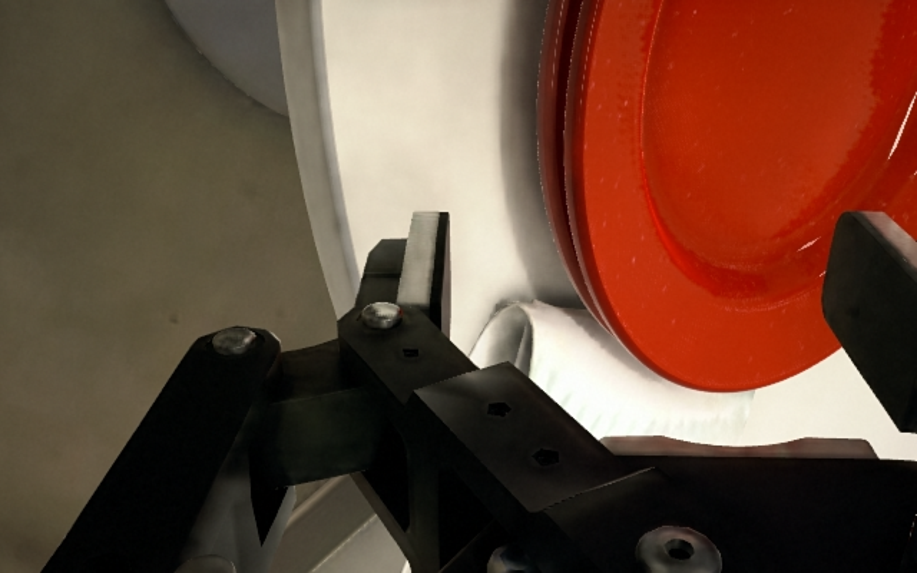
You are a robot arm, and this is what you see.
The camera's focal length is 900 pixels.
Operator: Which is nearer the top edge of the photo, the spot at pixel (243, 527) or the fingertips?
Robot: the fingertips
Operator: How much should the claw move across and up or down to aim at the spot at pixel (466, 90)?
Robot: 3.3cm left / 0.1cm up
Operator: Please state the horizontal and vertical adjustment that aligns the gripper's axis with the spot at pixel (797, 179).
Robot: 9.5cm right / 5.5cm down
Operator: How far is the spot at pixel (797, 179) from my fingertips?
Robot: 21.1cm
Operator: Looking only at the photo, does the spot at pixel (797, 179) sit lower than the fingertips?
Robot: no
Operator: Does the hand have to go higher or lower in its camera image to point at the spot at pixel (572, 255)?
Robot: down
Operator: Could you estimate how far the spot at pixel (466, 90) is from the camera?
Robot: 26.3cm
